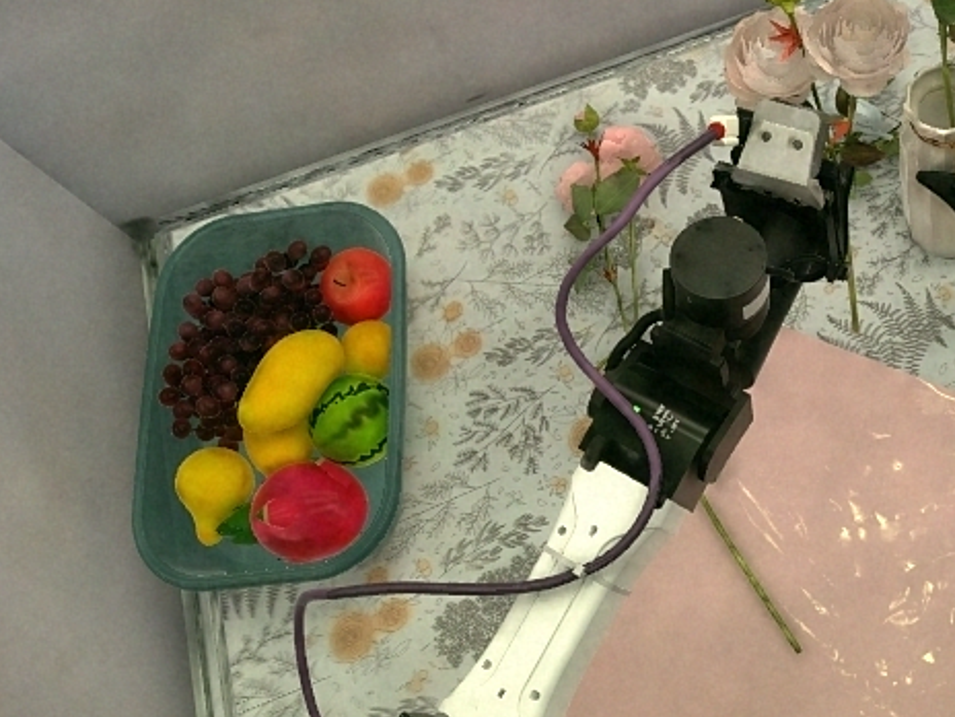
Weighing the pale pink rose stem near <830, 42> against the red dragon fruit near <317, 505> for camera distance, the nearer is the pale pink rose stem.
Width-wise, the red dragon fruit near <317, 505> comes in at 0.10 m.
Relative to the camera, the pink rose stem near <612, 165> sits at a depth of 1.45 m.
